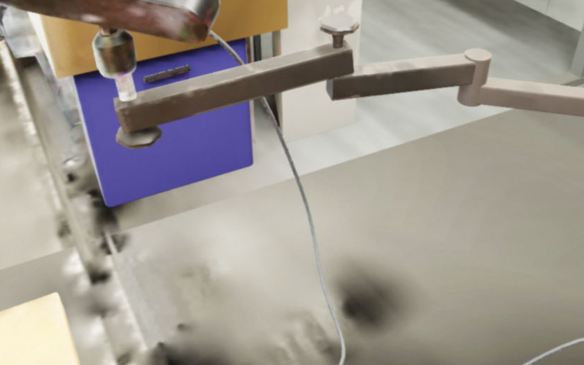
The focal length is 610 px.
Say the depth of point (238, 68). (in mm) Leave out the unit. Answer: 497
Range to point (87, 109), in mm? Leave out the unit. Answer: 1740
In terms of distance from the camera, by what margin does point (347, 83) exceed point (202, 11), in mm? Leave out the unit. Answer: 122
Please report the distance between the lens and point (500, 87). (in mm) Leave out the unit. Answer: 549
Distance from camera to point (105, 55): does it exceed 200 mm? (yes/no) Answer: yes
Tell me how far into the scene point (299, 79) sits, measured from the camera. (in mm) Leave out the unit. Answer: 503
